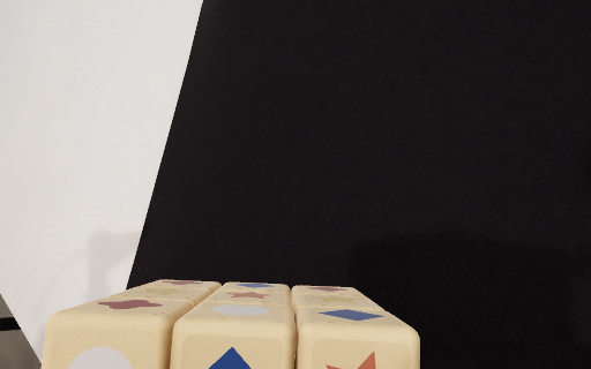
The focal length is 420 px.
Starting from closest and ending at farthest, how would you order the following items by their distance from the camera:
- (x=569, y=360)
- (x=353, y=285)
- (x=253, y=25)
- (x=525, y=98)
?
(x=569, y=360), (x=525, y=98), (x=353, y=285), (x=253, y=25)

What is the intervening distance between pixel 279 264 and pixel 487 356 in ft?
0.337

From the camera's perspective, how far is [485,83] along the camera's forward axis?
15.9 centimetres

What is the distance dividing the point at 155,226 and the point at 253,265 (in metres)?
0.105

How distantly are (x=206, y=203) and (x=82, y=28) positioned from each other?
1.113 ft

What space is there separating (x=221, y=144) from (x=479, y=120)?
0.155 metres

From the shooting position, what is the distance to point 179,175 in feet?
0.939

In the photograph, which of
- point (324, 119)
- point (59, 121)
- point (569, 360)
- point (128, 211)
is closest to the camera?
point (569, 360)

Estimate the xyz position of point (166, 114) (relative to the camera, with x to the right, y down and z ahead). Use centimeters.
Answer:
(-9.8, -5.3, 32.1)

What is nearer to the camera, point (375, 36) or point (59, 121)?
point (375, 36)

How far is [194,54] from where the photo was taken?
0.979 feet

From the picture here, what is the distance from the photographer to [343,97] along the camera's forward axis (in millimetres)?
203

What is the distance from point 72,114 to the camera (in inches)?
17.77

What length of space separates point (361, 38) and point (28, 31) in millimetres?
624

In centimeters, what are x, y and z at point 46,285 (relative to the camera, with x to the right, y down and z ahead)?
(-25.0, 10.1, 42.1)

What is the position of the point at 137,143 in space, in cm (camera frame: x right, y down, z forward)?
(-12.9, -3.4, 34.3)

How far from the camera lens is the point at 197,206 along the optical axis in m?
0.266

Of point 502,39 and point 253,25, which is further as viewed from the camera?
point 253,25

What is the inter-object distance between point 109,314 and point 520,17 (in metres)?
0.165

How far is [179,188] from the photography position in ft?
0.931

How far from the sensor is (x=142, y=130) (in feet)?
1.121

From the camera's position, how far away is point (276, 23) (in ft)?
0.802

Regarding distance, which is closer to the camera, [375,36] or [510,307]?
[510,307]
